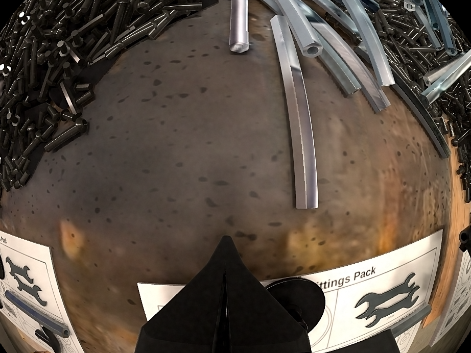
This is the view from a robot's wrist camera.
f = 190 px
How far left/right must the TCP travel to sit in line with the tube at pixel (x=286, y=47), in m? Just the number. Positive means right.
0.051
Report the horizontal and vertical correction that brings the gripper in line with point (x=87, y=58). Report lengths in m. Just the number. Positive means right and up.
-0.152, 0.140
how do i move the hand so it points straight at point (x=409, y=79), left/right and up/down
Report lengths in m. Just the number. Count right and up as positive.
0.223, 0.133
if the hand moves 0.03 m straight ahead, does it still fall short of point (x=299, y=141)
Yes.
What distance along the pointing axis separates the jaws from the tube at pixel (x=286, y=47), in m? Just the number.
0.091
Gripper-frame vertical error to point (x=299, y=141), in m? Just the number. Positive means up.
0.049
